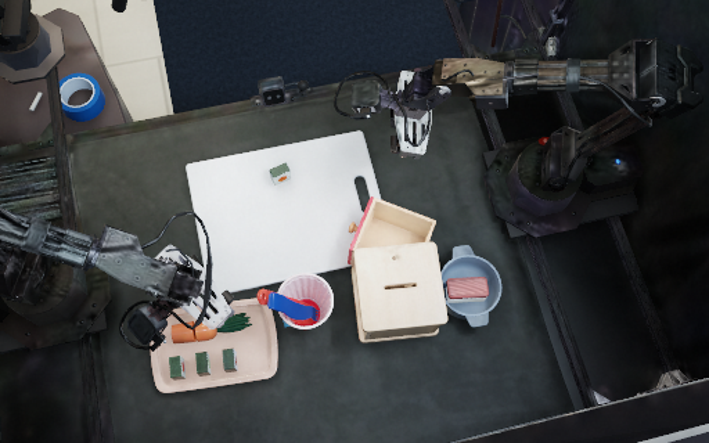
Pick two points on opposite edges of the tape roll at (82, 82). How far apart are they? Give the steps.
True span ≈ 11.0 cm
Opposite edges: (79, 73), (85, 120)
Span in pixels = √((85 − 79)² + (120 − 73)²) = 47 px
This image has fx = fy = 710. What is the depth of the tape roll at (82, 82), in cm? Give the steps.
Depth = focal length × true span ÷ span in pixels = 710 × 11.0 ÷ 47 = 166.2 cm
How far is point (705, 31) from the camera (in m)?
1.093
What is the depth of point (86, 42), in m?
1.728
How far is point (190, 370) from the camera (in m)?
1.278
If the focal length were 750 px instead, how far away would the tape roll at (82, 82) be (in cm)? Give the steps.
Depth = focal length × true span ÷ span in pixels = 750 × 11.0 ÷ 47 = 175.5 cm
